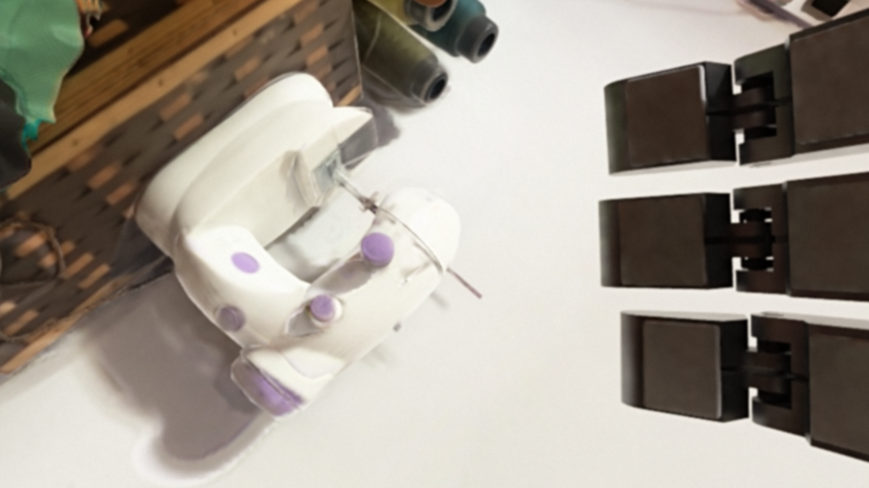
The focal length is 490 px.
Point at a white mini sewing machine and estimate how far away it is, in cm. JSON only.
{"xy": [289, 353], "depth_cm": 33.1}
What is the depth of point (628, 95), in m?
0.15
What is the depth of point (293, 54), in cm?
39.7
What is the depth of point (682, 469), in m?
0.42
